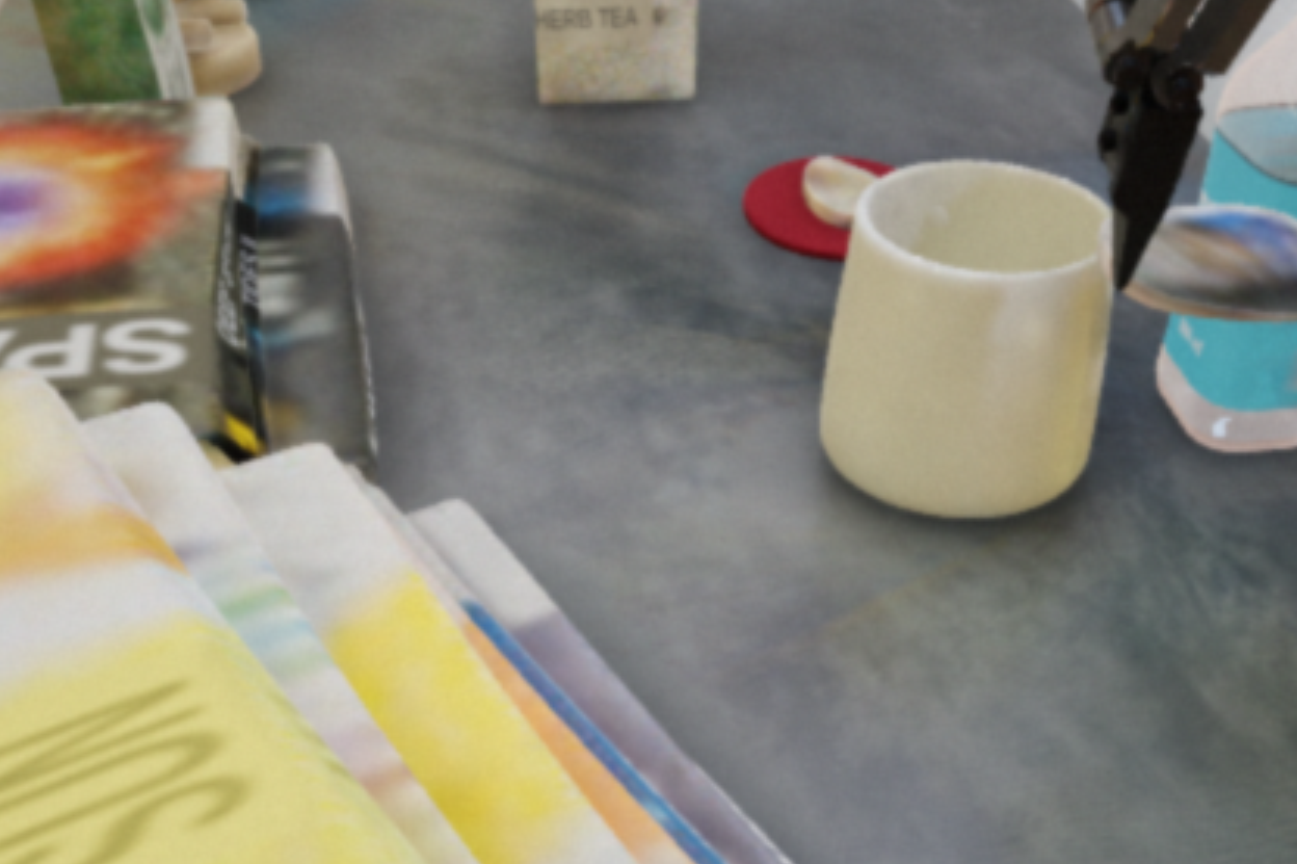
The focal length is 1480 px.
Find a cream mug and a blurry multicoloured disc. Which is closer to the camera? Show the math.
Cream mug: at (986, 378), depth ≈ 44.7 cm
Blurry multicoloured disc: at (1217, 251), depth ≈ 37.3 cm
Compare the depths: 37.3 < 44.7
Closer to the camera: blurry multicoloured disc
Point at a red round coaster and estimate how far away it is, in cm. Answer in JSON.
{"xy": [777, 210], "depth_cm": 63.1}
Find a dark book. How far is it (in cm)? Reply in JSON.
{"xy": [250, 325], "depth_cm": 49.4}
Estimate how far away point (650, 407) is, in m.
0.522
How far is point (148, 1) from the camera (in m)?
0.600
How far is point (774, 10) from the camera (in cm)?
81.7
